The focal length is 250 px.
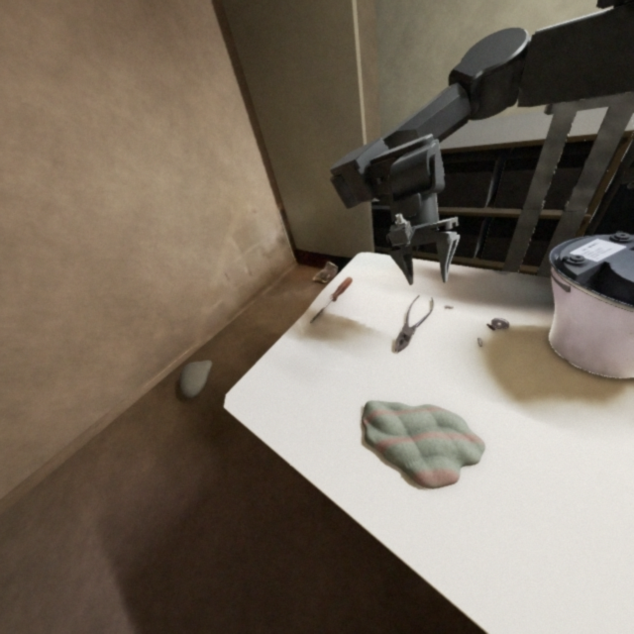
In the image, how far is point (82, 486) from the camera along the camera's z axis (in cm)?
132.4

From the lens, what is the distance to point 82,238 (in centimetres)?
129.4

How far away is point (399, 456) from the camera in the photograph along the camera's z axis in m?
0.34

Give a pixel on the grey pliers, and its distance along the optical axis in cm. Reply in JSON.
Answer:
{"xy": [405, 337], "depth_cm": 50.8}

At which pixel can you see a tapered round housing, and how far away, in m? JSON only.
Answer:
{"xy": [590, 323], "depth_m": 0.349}

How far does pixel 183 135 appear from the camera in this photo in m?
1.51

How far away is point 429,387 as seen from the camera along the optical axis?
42.8 centimetres

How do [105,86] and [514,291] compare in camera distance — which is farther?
[105,86]

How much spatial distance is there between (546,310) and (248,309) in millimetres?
1999

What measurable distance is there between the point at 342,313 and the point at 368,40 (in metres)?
1.90

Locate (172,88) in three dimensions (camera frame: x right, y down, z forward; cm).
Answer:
(-82.0, -129.9, 141.1)

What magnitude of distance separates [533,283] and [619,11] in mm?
448

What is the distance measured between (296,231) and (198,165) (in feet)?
2.88

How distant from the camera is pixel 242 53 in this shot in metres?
1.51

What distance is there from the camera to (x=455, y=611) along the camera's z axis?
76.4 cm

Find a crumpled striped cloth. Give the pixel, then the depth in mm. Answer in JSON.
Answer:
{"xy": [430, 434], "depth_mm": 348}

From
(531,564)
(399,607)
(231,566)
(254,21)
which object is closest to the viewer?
(531,564)

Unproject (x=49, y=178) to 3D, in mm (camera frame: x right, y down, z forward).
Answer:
(-1244, -641, 1151)

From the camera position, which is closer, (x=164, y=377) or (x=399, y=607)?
(x=399, y=607)

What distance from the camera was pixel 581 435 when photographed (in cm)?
33.3
